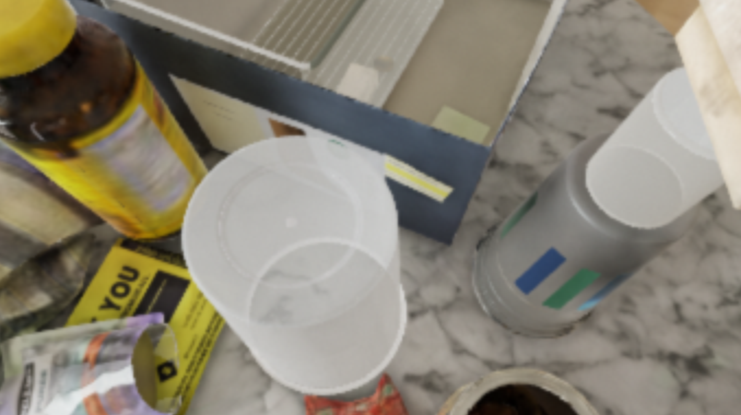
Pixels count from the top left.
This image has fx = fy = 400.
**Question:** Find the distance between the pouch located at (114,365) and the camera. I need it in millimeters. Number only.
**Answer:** 227

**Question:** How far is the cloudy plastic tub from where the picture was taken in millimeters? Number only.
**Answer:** 156

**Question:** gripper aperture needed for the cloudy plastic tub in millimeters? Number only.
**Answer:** 83

